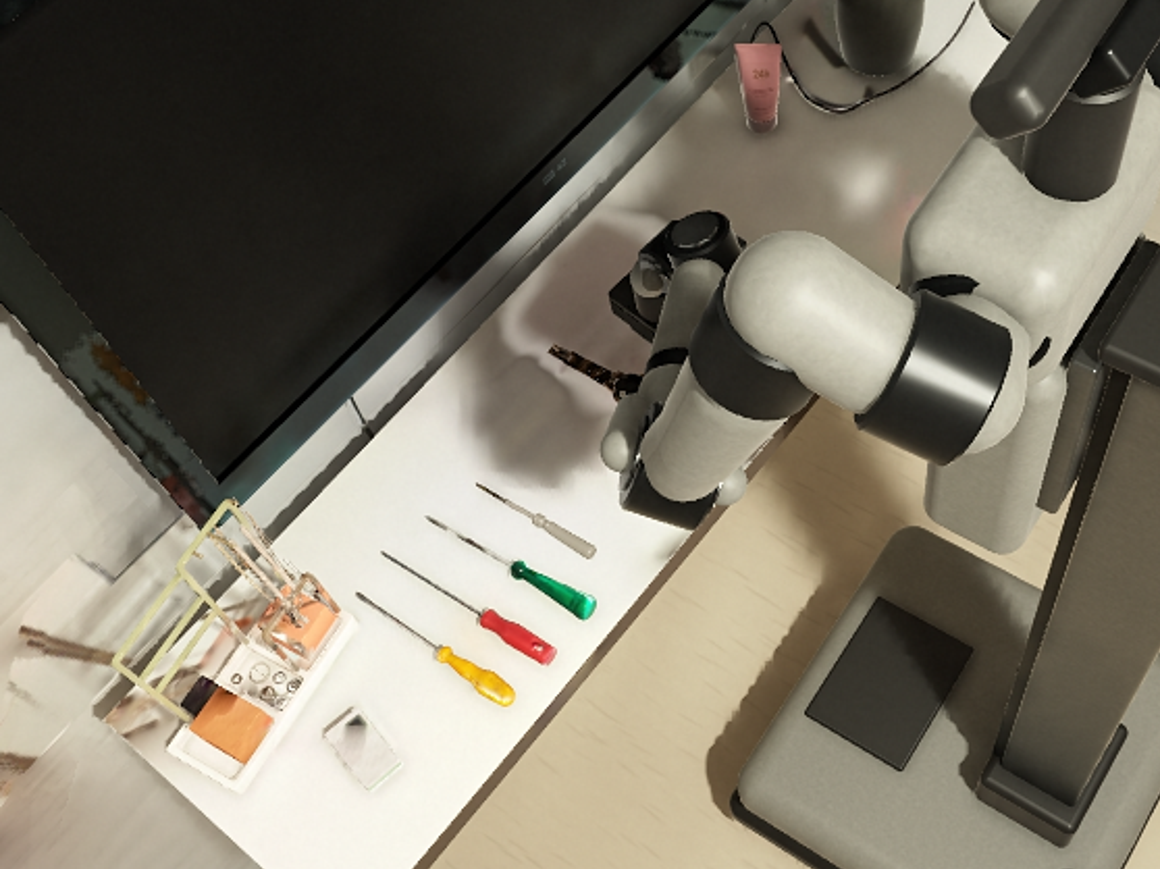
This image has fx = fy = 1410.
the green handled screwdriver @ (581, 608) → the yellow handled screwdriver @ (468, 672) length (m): 0.12
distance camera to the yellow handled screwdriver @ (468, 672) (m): 1.36
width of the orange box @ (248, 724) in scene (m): 0.06
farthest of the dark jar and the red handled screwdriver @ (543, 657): dark jar
